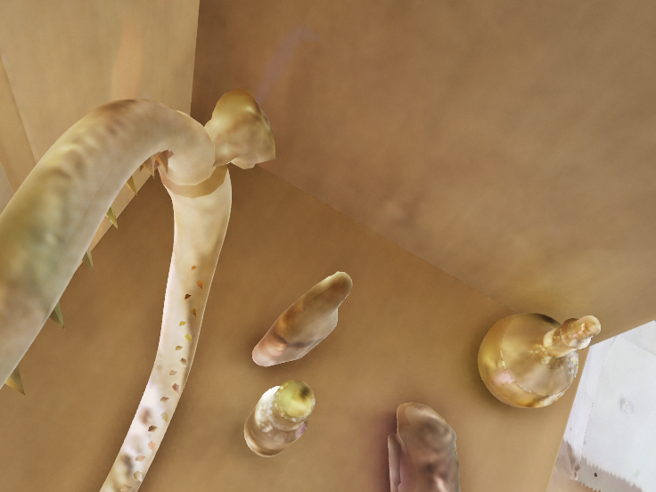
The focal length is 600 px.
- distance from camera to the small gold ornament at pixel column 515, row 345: 261 millimetres
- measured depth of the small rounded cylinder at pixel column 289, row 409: 198 millimetres
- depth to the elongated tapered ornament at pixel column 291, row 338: 226 millimetres
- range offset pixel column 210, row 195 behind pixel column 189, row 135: 28 millimetres
